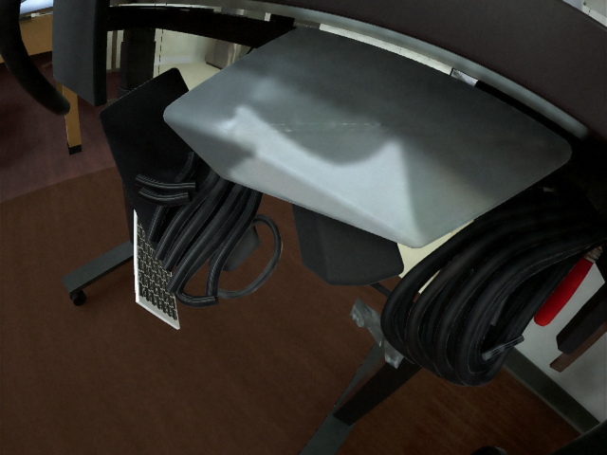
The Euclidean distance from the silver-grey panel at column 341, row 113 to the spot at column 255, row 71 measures 37 millimeters.
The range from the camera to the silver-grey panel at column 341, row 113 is 90 millimeters.
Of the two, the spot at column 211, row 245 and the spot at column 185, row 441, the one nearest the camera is the spot at column 211, row 245.
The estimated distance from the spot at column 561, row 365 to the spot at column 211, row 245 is 339 millimeters.
